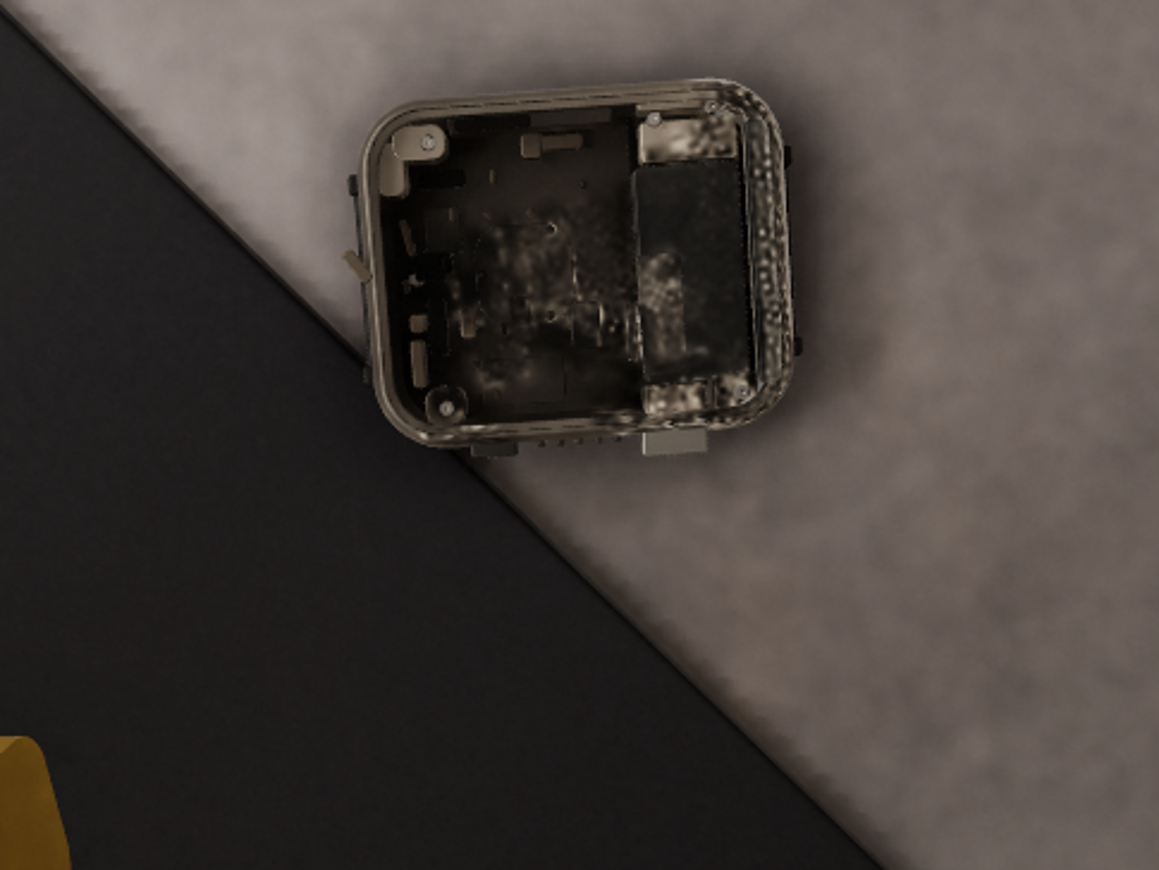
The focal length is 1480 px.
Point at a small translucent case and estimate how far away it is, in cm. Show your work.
Pixel: (522, 328)
Endpoints: (361, 284), (793, 261)
Size in pixels = √((793 − 361)² + (284 − 261)²) = 433 px
True size ≈ 4.4 cm
Distance = focal length × true size / size in pixels = 1480 × 4.4 / 433 = 15.0 cm
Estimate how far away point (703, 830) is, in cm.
16.8
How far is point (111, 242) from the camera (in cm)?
16.1
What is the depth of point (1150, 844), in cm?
17.0
